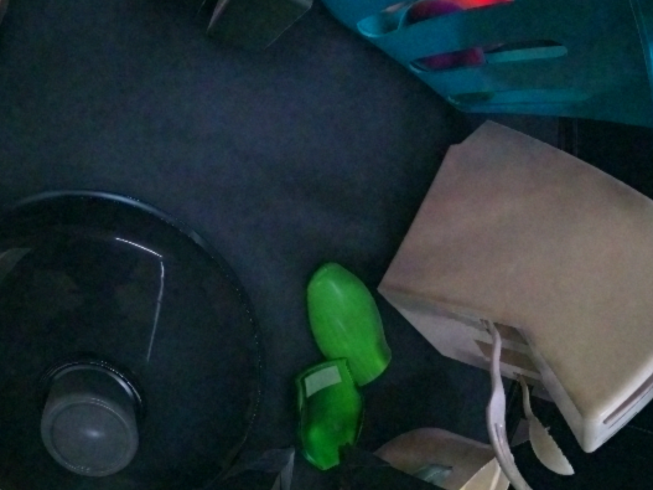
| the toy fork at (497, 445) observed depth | 73 mm |
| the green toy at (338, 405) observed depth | 134 mm |
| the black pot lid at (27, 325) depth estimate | 61 mm |
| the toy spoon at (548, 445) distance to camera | 95 mm |
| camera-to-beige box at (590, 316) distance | 73 mm |
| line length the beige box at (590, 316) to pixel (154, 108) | 142 mm |
